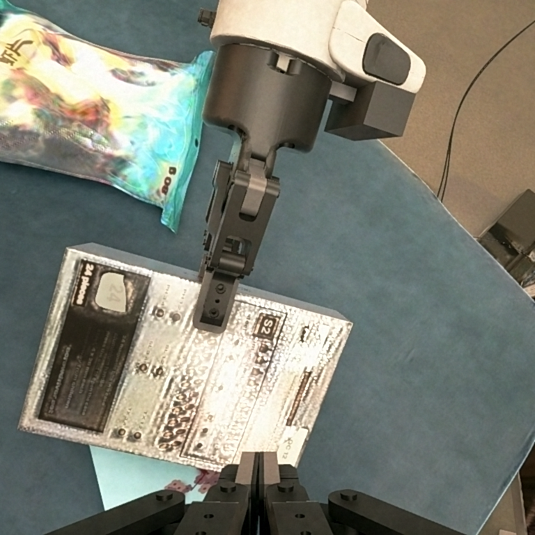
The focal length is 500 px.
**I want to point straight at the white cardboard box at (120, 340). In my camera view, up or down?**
That's a move up.

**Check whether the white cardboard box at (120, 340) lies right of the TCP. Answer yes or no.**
no

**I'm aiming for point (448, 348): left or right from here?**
My answer: right.

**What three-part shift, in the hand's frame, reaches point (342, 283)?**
It's 2.8 inches to the right, 3.2 inches up and 10.7 inches forward.

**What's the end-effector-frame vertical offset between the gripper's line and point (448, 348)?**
Offset is 0.8 inches up.

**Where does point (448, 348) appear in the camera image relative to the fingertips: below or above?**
In the camera image, point (448, 348) is above the fingertips.

